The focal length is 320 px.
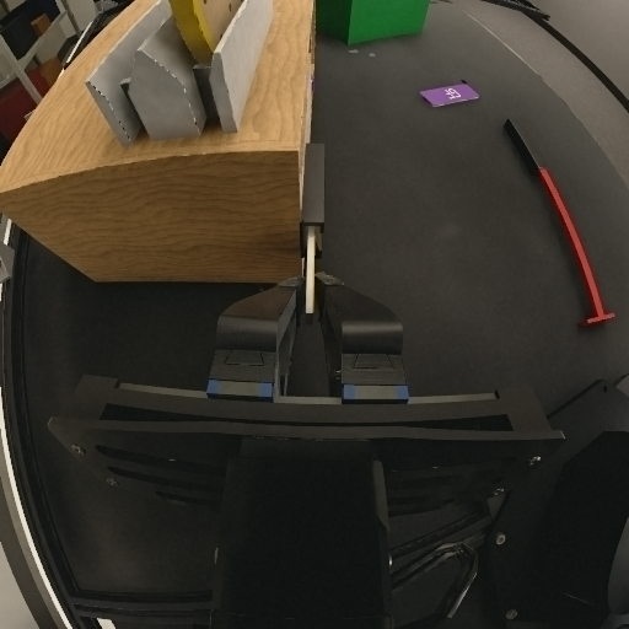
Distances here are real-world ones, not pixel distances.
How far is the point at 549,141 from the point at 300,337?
1.253 feet

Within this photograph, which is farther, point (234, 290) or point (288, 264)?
point (234, 290)

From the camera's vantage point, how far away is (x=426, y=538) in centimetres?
17.2

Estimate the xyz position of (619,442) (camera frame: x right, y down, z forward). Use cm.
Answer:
(21.2, 8.9, 14.1)

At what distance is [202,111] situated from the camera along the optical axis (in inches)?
3.96

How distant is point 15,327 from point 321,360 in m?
0.266

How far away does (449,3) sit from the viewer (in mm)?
411

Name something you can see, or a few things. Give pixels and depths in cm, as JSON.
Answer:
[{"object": "red stick", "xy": [528, 156], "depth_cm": 25.7}, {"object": "gf card", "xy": [435, 98], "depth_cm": 28.5}, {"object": "wheat card", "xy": [308, 283], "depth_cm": 14.6}]

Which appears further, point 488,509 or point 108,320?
point 108,320

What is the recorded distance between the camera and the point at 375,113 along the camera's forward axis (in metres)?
0.277

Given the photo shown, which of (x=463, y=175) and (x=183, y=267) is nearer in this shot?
(x=183, y=267)

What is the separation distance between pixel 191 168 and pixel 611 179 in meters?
0.492

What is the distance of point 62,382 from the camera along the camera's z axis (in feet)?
0.651

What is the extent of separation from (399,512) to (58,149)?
21.1 centimetres

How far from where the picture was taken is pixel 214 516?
7.02 inches

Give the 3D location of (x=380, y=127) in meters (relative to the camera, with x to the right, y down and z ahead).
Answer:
(0.063, -0.179, 0.271)

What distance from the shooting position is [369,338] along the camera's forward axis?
98 mm

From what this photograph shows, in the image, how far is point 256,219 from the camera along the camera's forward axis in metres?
0.145
